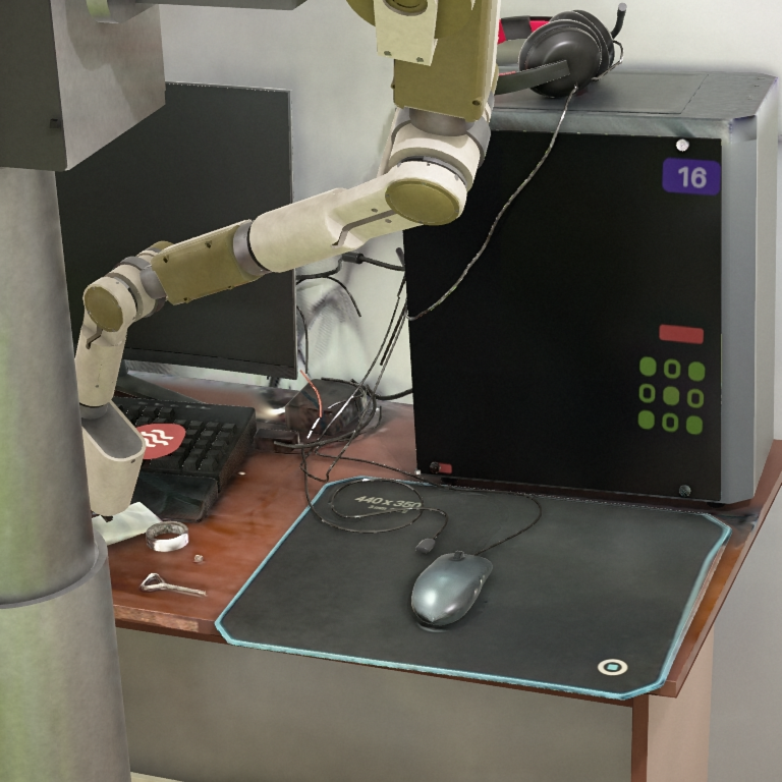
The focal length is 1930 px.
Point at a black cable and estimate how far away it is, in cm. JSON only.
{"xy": [356, 258], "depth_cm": 217.7}
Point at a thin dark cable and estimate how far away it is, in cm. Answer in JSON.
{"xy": [426, 545], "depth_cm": 197.6}
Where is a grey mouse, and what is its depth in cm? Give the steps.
Pixel: (431, 603)
Edges: (422, 572), (474, 600)
Size in pixels = sqrt((474 - 422)^2 + (600 - 572)^2) = 59 px
True size ≈ 5.9 cm
Distance from the camera = focal length * true size / size in pixels = 1930 * 5.9 / 59 = 193.0 cm
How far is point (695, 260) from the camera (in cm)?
191.0
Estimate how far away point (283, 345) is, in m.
2.191
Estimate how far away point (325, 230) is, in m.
1.582
